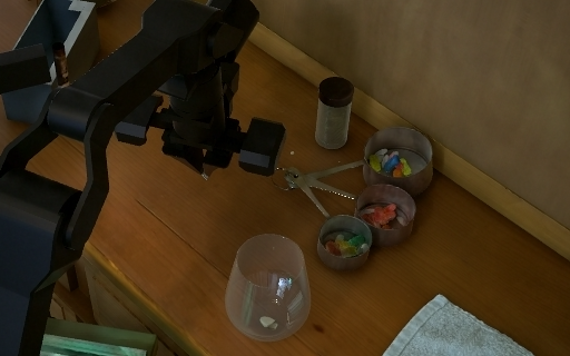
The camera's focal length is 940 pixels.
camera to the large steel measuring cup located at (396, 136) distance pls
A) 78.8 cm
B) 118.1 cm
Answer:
B
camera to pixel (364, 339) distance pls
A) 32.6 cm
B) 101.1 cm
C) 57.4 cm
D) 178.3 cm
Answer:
B
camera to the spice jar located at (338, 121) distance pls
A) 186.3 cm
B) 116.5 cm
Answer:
B
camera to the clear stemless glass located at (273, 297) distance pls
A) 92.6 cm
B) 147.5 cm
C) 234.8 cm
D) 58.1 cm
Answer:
A
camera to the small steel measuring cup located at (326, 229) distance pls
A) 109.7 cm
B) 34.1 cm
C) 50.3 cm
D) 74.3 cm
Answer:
A
